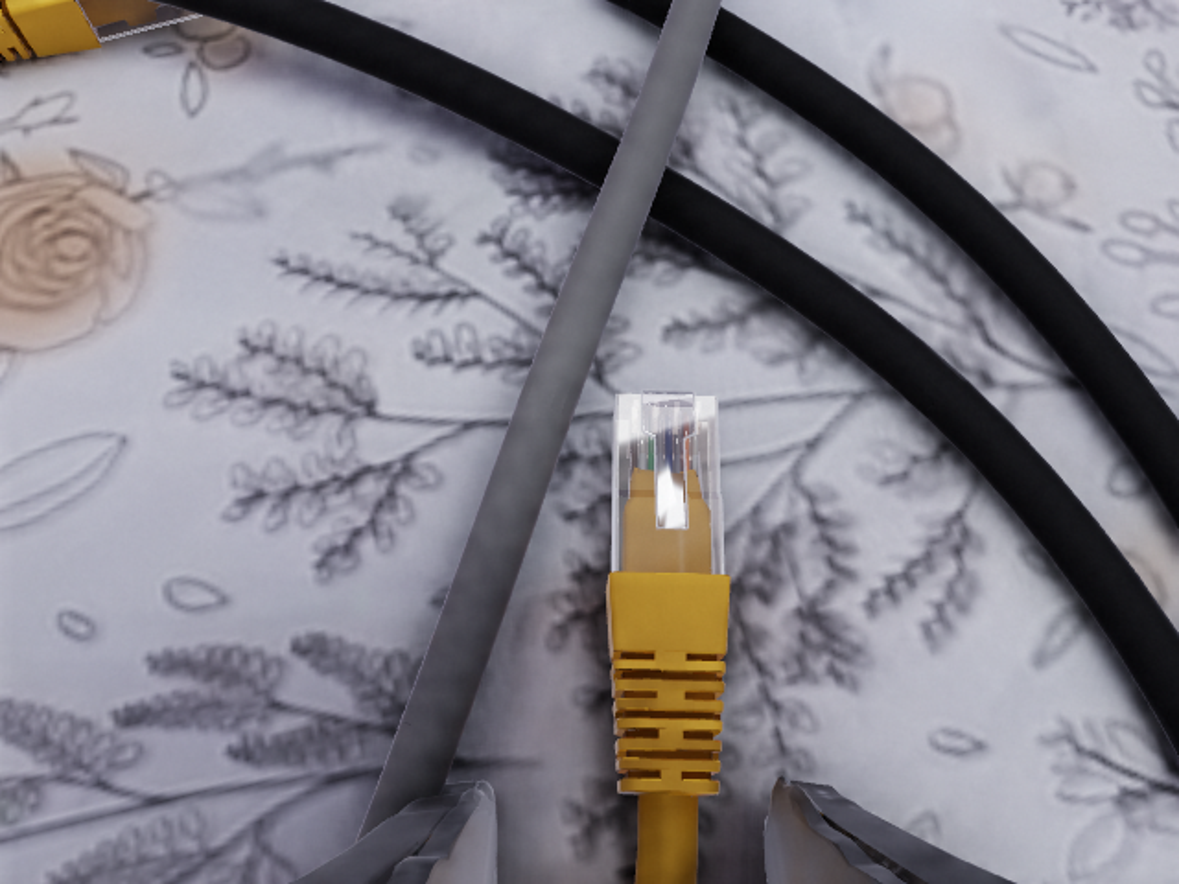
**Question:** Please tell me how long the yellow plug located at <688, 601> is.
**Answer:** 43 mm

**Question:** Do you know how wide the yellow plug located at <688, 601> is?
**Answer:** 13 mm

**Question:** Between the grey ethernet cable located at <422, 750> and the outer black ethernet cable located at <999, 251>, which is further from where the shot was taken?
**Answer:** The outer black ethernet cable

